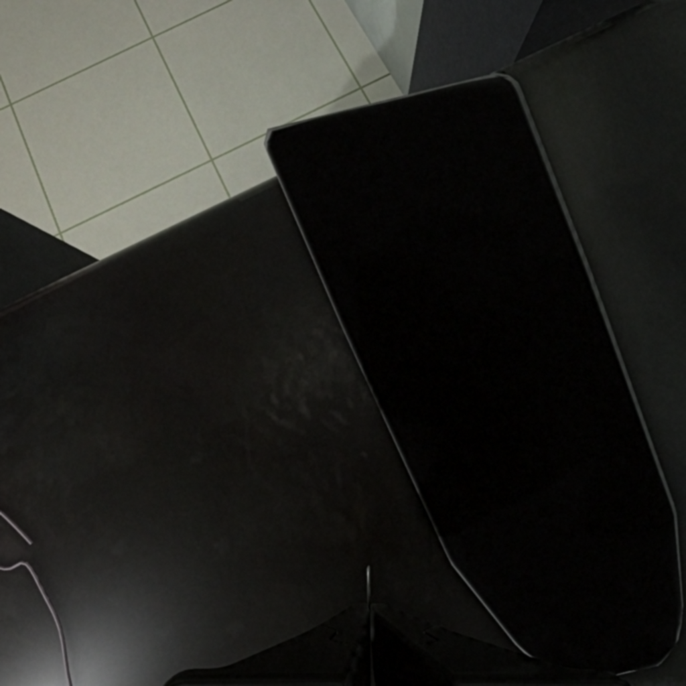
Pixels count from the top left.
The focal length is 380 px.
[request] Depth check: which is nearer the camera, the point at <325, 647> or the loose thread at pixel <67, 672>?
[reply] point at <325, 647>
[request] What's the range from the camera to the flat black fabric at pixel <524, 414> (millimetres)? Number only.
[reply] 142
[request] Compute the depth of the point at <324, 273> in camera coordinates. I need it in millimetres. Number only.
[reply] 158
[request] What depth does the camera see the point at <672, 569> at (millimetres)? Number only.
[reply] 135
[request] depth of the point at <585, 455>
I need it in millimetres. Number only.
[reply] 140
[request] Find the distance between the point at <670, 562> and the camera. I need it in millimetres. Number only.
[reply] 135
